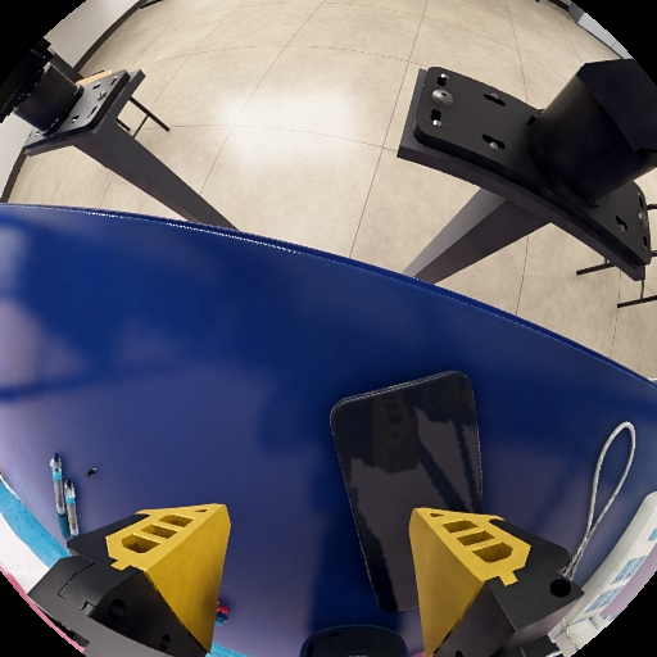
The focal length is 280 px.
1. Give the depth of the spot at pixel <180, 212> relative to the camera.
~447 millimeters
2. Which has the lower depth value, the spot at pixel <368, 624> or the spot at pixel <529, 307>?
the spot at pixel <368, 624>
3. The spot at pixel <558, 359> is how far from the camera?
~128 millimeters
4. Work out how far the spot at pixel <596, 398> is from the spot at pixel <529, 307>.
~865 millimeters
5. How much is the distance from the spot at pixel <180, 212> to the spot at pixel <368, 624>?
~635 millimeters
